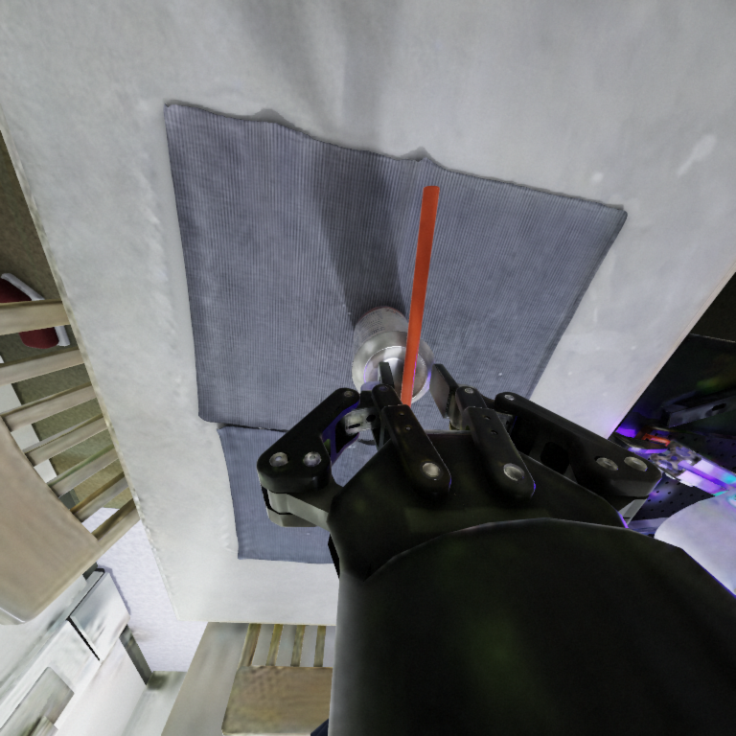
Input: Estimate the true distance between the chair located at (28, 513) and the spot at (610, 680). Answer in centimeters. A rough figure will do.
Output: The distance from the chair located at (28, 513) to the spot at (610, 680) is 60 centimeters.
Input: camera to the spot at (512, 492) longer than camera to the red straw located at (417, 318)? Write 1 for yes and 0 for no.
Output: 0
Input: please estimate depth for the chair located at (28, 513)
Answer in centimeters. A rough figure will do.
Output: From the viewpoint of this photo, the chair located at (28, 513) is 32 centimeters away.
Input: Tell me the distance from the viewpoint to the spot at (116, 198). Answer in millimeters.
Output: Seen from the camera, the spot at (116, 198) lies at a depth of 225 millimeters.
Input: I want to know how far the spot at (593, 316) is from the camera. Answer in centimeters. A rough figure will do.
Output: The distance between the lens and the spot at (593, 316) is 29 centimeters.
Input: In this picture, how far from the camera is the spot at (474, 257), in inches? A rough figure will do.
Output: The spot at (474, 257) lies at roughly 10 inches from the camera.
